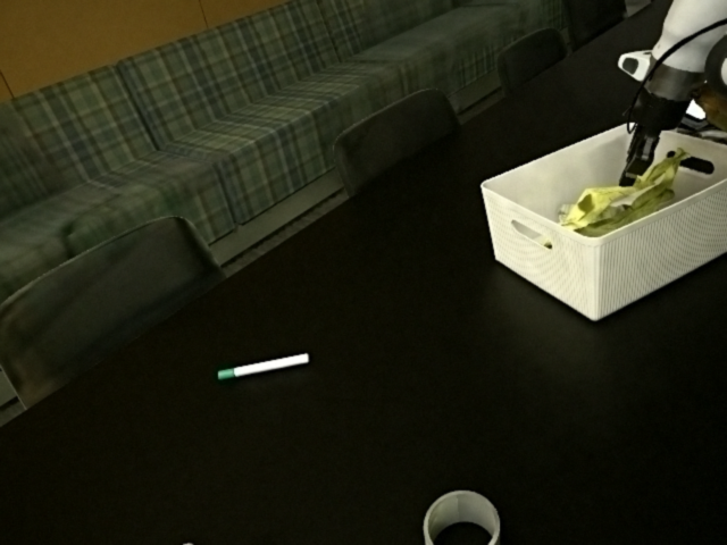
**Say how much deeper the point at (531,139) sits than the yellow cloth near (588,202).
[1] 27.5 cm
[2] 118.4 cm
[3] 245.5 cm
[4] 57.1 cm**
4

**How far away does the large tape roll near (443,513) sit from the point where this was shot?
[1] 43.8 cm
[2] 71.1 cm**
2

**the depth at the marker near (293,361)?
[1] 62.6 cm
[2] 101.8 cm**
2

